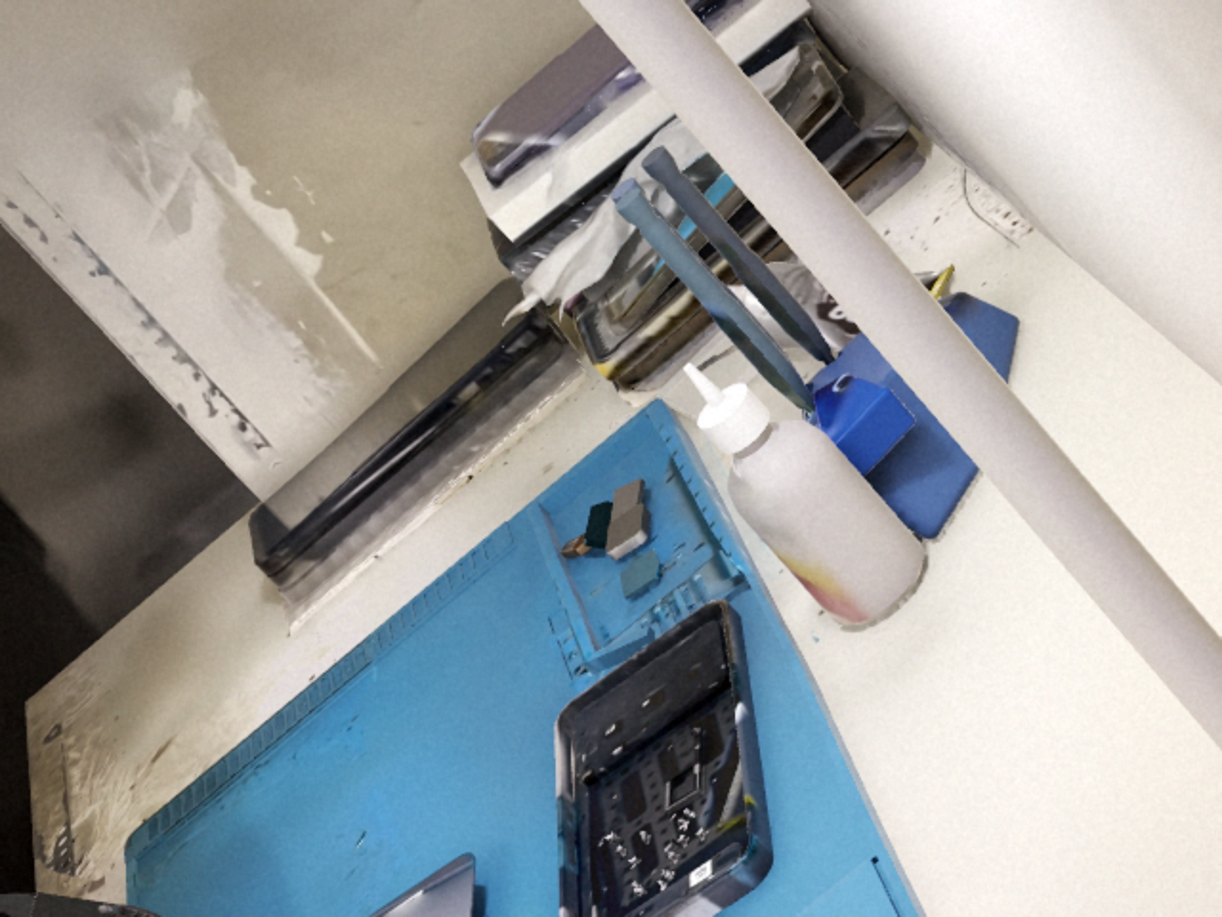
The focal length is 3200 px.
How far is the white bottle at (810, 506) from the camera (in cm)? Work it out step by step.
True size ~ 7.2 cm
Endpoints: (754, 441), (896, 605)
Apparent size = sqrt((896 - 754)**2 + (605 - 441)**2) = 217 px
Distance = focal length * true size / apparent size = 3200 * 7.2 / 217 = 106.2 cm
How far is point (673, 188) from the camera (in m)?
1.09
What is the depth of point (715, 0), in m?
1.32
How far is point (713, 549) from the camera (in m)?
1.15
